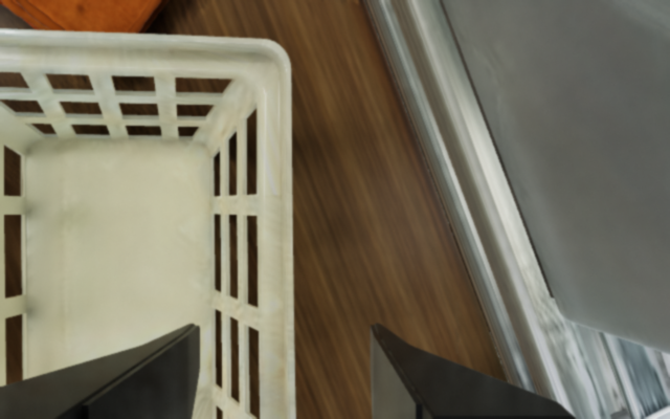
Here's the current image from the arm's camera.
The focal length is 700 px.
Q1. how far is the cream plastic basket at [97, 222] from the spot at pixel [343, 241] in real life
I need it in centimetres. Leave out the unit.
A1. 8.4

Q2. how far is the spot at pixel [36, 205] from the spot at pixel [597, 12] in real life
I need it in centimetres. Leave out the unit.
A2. 17.8

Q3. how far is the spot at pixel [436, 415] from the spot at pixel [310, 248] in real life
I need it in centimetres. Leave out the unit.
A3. 15.2

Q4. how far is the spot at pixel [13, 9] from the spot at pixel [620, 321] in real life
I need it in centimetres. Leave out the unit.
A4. 20.3

